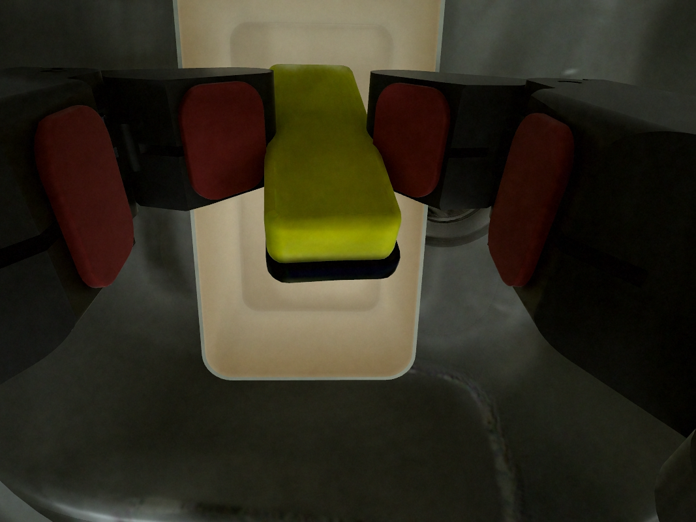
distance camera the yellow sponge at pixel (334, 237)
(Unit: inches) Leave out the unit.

4.3

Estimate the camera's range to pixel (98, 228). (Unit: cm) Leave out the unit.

7.1

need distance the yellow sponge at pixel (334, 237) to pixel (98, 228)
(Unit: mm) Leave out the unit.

60

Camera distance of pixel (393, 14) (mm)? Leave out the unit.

232

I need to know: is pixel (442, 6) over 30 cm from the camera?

No.

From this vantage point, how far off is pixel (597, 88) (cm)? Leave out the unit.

9.2

